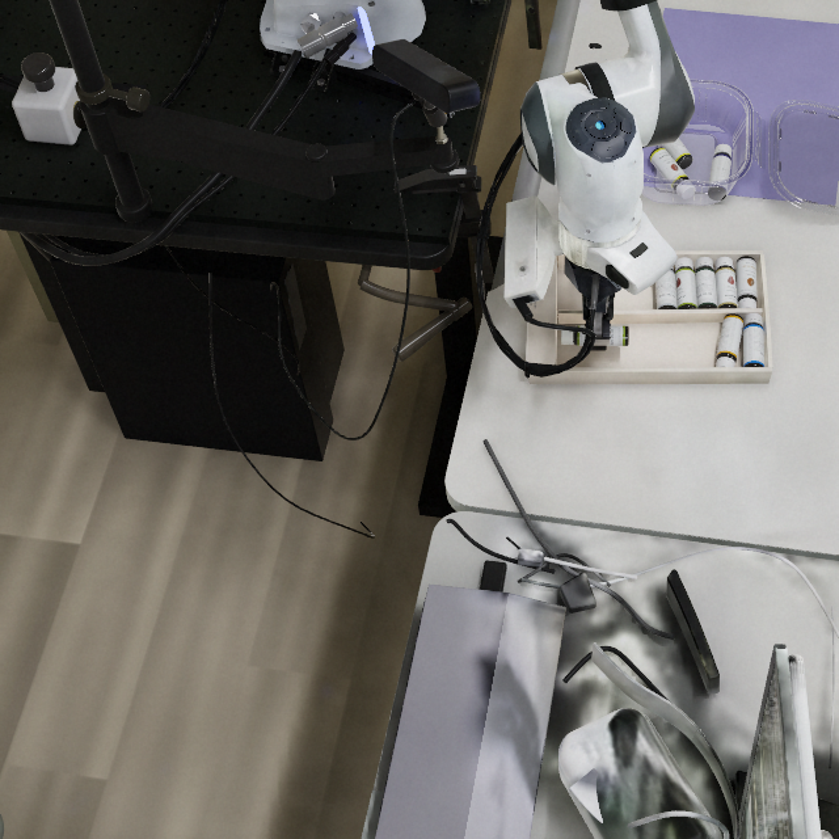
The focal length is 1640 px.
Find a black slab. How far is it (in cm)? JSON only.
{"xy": [709, 667], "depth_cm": 166.5}
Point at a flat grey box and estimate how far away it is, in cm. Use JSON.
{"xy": [455, 688], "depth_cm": 166.5}
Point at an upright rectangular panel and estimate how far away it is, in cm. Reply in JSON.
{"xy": [784, 800], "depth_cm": 118.4}
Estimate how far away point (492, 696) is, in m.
1.66
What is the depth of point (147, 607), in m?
2.63
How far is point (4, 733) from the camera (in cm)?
253.0
